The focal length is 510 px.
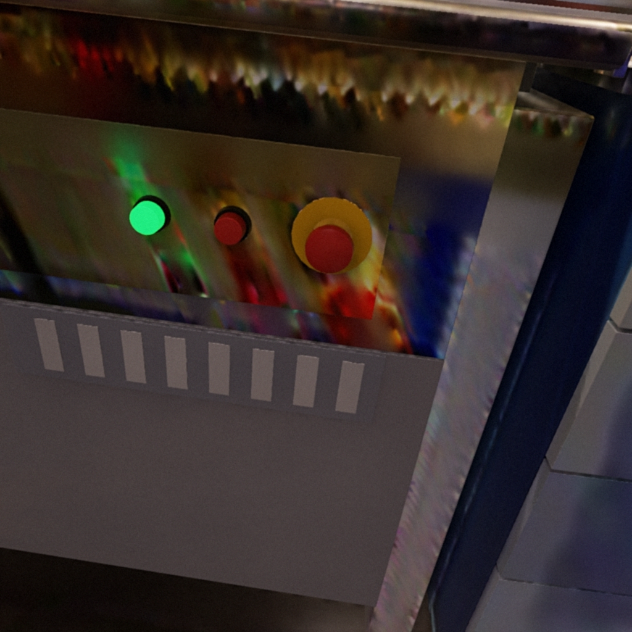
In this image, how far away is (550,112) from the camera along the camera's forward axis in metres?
0.387

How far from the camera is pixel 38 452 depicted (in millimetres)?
636

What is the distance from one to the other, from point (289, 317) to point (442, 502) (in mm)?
306

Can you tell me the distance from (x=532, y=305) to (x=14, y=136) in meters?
0.497

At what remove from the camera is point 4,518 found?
713 millimetres

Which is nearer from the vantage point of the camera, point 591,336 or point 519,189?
point 591,336

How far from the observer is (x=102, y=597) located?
2.707ft

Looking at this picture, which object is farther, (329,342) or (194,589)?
(194,589)

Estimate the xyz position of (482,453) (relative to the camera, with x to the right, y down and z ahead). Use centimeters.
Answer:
(19.3, 16.0, 59.2)

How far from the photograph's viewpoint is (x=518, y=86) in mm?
379

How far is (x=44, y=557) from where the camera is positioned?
87.3cm

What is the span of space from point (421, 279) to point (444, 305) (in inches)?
1.37

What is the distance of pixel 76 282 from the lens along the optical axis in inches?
19.94

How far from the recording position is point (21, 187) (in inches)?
18.07

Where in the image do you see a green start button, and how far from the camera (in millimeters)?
[149,220], 441 millimeters

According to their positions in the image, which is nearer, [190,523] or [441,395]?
[441,395]

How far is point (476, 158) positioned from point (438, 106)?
0.052 metres

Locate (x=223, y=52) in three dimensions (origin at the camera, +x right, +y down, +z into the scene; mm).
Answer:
(-71, -201, 388)

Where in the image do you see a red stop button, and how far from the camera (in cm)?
(229, 234), 43.9 cm
